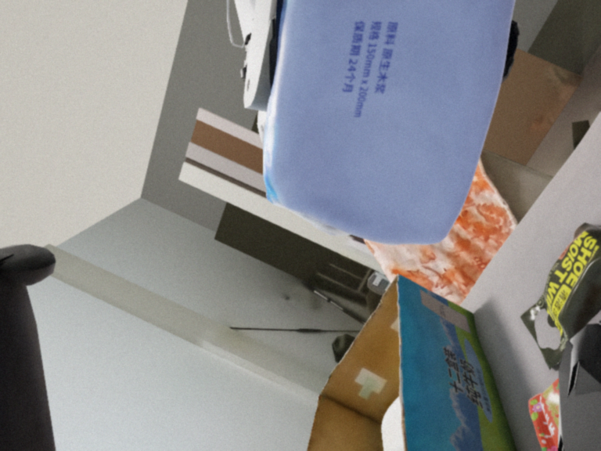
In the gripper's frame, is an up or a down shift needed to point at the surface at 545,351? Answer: down
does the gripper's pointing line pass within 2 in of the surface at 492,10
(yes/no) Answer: no
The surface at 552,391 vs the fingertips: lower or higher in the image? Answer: lower
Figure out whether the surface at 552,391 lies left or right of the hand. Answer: right
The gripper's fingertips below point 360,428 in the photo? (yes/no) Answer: no
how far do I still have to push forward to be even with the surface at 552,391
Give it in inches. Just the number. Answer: 6.9
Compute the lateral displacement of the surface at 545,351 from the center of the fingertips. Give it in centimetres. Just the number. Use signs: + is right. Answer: 22.3
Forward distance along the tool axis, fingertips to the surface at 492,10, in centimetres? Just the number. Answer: 5.1
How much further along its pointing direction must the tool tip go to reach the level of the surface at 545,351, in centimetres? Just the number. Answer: 25.6
